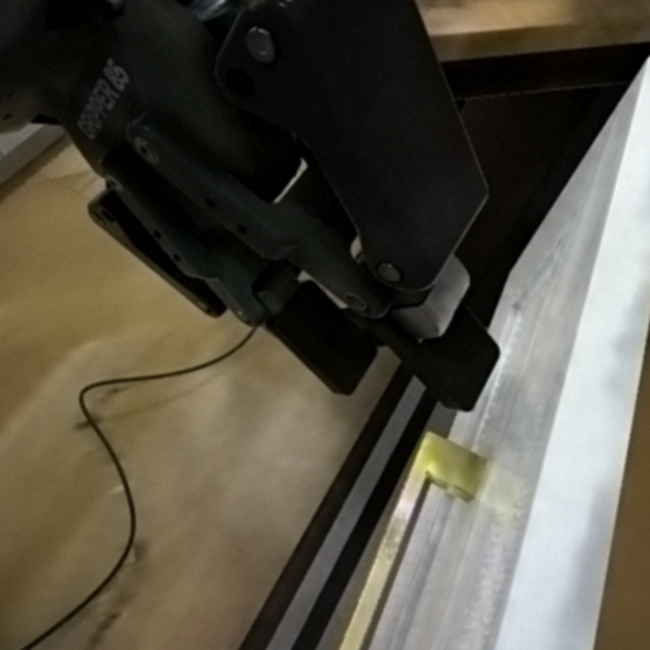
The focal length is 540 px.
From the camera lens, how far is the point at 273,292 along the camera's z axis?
0.553 feet

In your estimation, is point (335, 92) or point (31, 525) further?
point (31, 525)

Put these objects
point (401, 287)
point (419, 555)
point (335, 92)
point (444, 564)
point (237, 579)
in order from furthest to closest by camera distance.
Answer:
point (237, 579), point (419, 555), point (444, 564), point (401, 287), point (335, 92)

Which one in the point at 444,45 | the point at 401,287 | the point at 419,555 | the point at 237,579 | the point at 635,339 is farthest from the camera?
the point at 237,579

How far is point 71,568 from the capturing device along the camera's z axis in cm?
89.6

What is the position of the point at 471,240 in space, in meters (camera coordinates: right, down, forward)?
(0.252, -0.152, 0.939)

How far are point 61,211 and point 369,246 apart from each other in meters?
1.344

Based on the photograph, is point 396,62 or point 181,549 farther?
point 181,549

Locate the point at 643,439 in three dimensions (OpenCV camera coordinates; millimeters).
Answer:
(170, 59, 310)

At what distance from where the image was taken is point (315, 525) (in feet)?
3.138

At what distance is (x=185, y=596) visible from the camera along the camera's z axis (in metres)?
0.895

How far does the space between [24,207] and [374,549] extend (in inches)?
42.76

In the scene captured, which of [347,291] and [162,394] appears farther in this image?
[162,394]

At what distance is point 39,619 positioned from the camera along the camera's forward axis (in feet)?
2.820

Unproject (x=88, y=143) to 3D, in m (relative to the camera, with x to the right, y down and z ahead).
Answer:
(-0.065, -0.050, 0.138)

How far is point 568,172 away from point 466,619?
2.270 ft

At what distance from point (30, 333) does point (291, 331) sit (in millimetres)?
1097

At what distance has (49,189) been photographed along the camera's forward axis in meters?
1.275

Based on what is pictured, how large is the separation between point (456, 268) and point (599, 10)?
1.735 feet

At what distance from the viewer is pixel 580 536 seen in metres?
0.141

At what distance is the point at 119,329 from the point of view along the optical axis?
1.108 meters

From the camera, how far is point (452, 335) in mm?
137

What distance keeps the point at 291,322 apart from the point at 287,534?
2.827 ft
